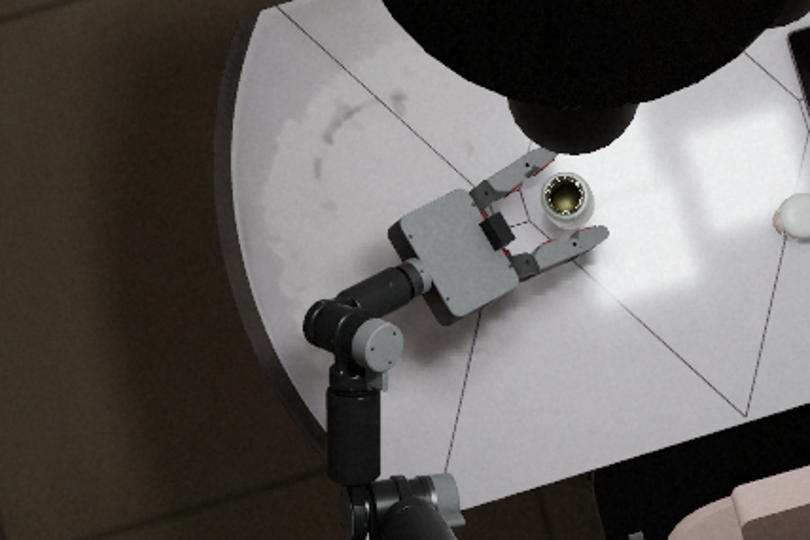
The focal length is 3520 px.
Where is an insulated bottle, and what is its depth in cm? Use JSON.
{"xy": [564, 196], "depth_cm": 459.3}
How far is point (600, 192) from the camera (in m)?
4.599
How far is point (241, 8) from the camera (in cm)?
538.1
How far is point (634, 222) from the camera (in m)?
4.595
